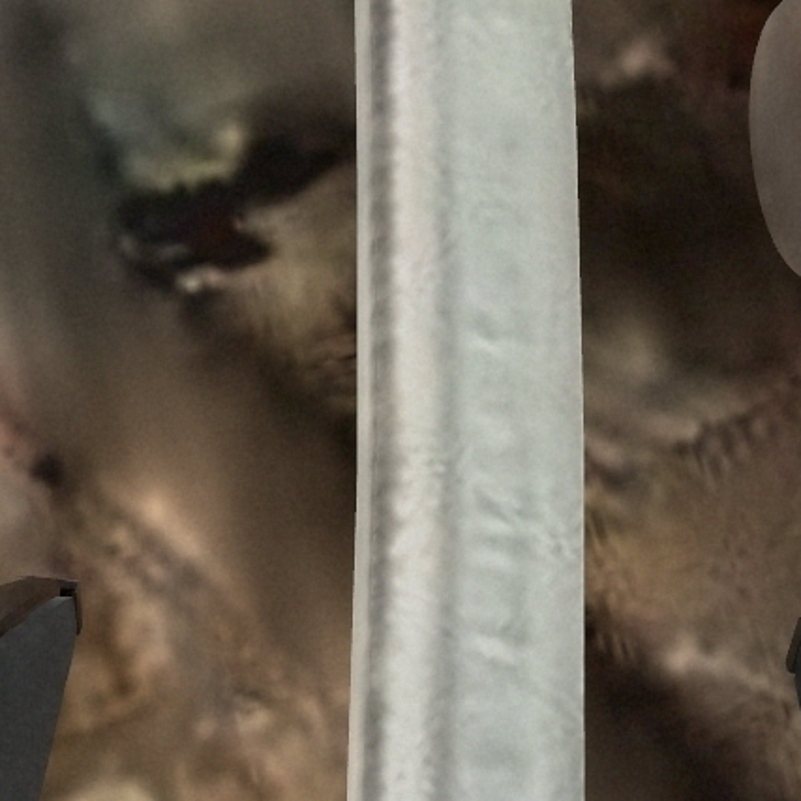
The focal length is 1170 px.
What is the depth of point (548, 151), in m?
0.114
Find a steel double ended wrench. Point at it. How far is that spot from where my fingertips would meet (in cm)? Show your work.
Where the fingertips would meet: at (447, 619), depth: about 11.0 cm
Steel double ended wrench: at (468, 173), depth: about 11.4 cm
Forward = object depth - fingertip depth = 11.4 - 11.0 = 0.4 cm
Right of the fingertips: about 0.2 cm
Down from the fingertips: about -4.3 cm
Total distance = sqrt(forward^2 + right^2 + down^2) = sqrt(0.4^2 + 0.2^2 + (-4.3)^2) = 4.3 cm
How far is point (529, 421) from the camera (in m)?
0.110
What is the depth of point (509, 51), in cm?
11.6
